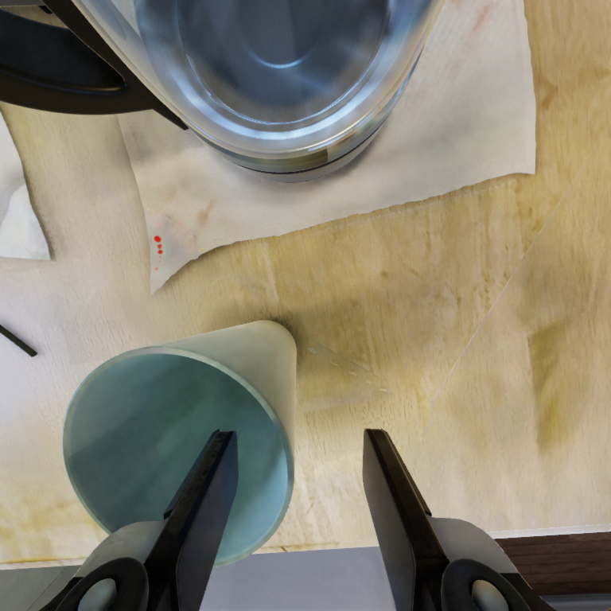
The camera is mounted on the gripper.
For the surface at (305,172), give the up-or-down offset from the gripper's boresight in the wrist image.
A) up: 12.3 centimetres B) down: 12.3 centimetres
A
Could you tell me the side and height adjustment to line the gripper up with the surface at (44,491)?
A) left: 28.2 centimetres; down: 17.3 centimetres B) right: 28.2 centimetres; up: 17.3 centimetres C) left: 28.2 centimetres; up: 17.3 centimetres D) right: 28.2 centimetres; down: 17.3 centimetres
A
How far left or right of the fingertips is the surface at (379,415)?
A) left: 6.7 centimetres B) right: 6.7 centimetres
B
How much does the wrist need to advance for the fingertips to be even with the surface at (44,491)?
A) 30.6 centimetres B) 62.3 centimetres C) 15.1 centimetres
C
Is the gripper going to be short of the surface at (305,172) even after moving 20 centimetres in the direction it points?
A) No B) Yes
A
Quick check: fingertips to the surface at (379,415), along the approach axis, how far?
A) 11.7 centimetres B) 21.2 centimetres
A
